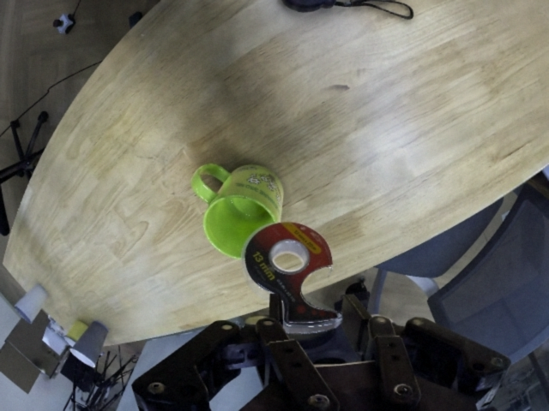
the green mug at [250, 191] vs the white cup at [31, 310], which is further away From the camera's viewpoint, the farther of the green mug at [250, 191] and the white cup at [31, 310] is the white cup.
which of the black tape measure at [327, 3] and the tape dispenser at [271, 279] does the camera see from farther away As for the black tape measure at [327, 3] and the tape dispenser at [271, 279], the farther away is the black tape measure.
nearer the camera? pixel [328, 180] or the grey cup at [95, 341] Between pixel [328, 180] and the grey cup at [95, 341], the one that comes first in depth is pixel [328, 180].
